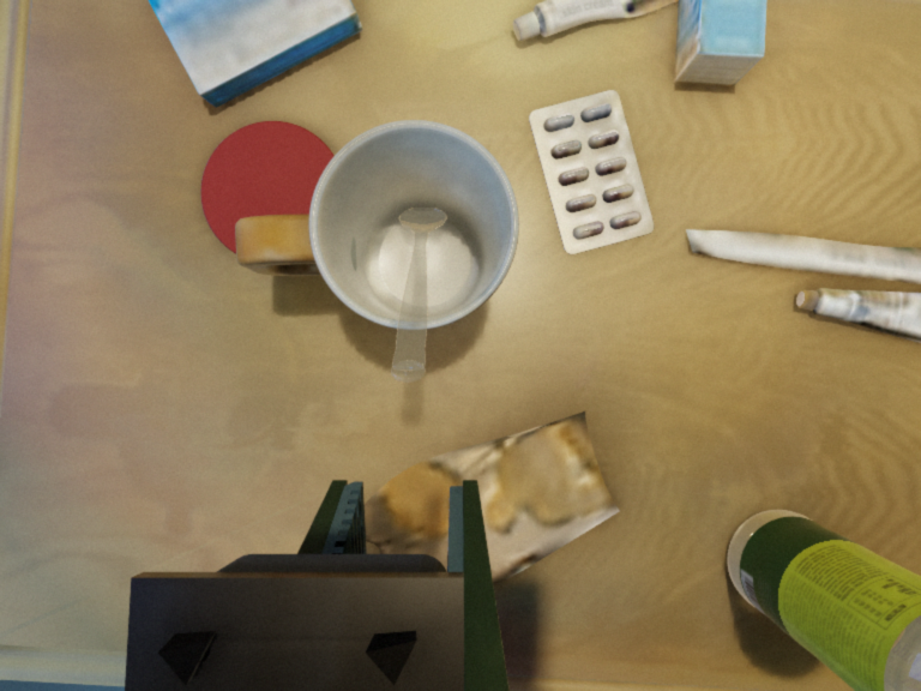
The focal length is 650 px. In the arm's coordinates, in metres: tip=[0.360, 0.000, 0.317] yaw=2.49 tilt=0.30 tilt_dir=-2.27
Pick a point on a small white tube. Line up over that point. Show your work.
Small white tube: pixel (880, 312)
Going straight down, the gripper lands at: (433, 415)
Offset right in the picture ≈ 0.274 m
Offset up in the picture ≈ 0.063 m
Picture right, in the arm's axes = (cos(yaw), sin(yaw)) = (cos(2.49), sin(2.49)) = (-0.795, 0.606)
Picture up, in the arm's axes = (-sin(yaw), cos(yaw)) = (-0.606, -0.795)
Move = offset right * picture right + offset up * picture up = 0.274 * (-0.795, 0.606) + 0.063 * (-0.606, -0.795) = (-0.256, 0.116) m
New position = tip + move = (0.360, 0.000) + (-0.256, 0.116) = (0.104, 0.116) m
Length of the move = sqrt((-0.256)^2 + 0.116^2) = 0.281 m
Lined up to begin with (within 0.02 m)? 0.281 >= 0.02, so no
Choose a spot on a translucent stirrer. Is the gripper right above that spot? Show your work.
Translucent stirrer: pixel (416, 281)
Going straight down, the gripper lands at: (433, 415)
Offset right in the picture ≈ -0.005 m
Offset up in the picture ≈ 0.073 m
Picture right, in the arm's axes = (cos(yaw), sin(yaw)) = (cos(2.49), sin(2.49)) = (-0.795, 0.606)
Picture up, in the arm's axes = (-sin(yaw), cos(yaw)) = (-0.606, -0.795)
Move = offset right * picture right + offset up * picture up = -0.005 * (-0.795, 0.606) + 0.073 * (-0.606, -0.795) = (-0.040, -0.061) m
New position = tip + move = (0.360, 0.000) + (-0.040, -0.061) = (0.320, -0.061) m
Length of the move = sqrt((-0.040)^2 + (-0.061)^2) = 0.073 m
Lined up (within 0.02 m)? 0.073 >= 0.02, so no
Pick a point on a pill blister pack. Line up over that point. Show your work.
Pill blister pack: pixel (595, 186)
Going straight down, the gripper lands at: (433, 415)
Offset right in the picture ≈ 0.100 m
Offset up in the picture ≈ 0.142 m
Picture right, in the arm's axes = (cos(yaw), sin(yaw)) = (cos(2.49), sin(2.49)) = (-0.795, 0.606)
Picture up, in the arm's axes = (-sin(yaw), cos(yaw)) = (-0.606, -0.795)
Move = offset right * picture right + offset up * picture up = 0.100 * (-0.795, 0.606) + 0.142 * (-0.606, -0.795) = (-0.166, -0.052) m
New position = tip + move = (0.360, 0.000) + (-0.166, -0.052) = (0.194, -0.052) m
Length of the move = sqrt((-0.166)^2 + (-0.052)^2) = 0.174 m
Lined up to begin with (within 0.02 m)? 0.174 >= 0.02, so no
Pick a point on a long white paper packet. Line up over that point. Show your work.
Long white paper packet: pixel (730, 245)
Going straight down, the gripper lands at: (433, 415)
Offset right in the picture ≈ 0.184 m
Offset up in the picture ≈ 0.105 m
Picture right, in the arm's axes = (cos(yaw), sin(yaw)) = (cos(2.49), sin(2.49)) = (-0.795, 0.606)
Picture up, in the arm's axes = (-sin(yaw), cos(yaw)) = (-0.606, -0.795)
Move = offset right * picture right + offset up * picture up = 0.184 * (-0.795, 0.606) + 0.105 * (-0.606, -0.795) = (-0.210, 0.028) m
New position = tip + move = (0.360, 0.000) + (-0.210, 0.028) = (0.150, 0.028) m
Length of the move = sqrt((-0.210)^2 + 0.028^2) = 0.212 m
Lined up to begin with (within 0.02 m)? 0.212 >= 0.02, so no
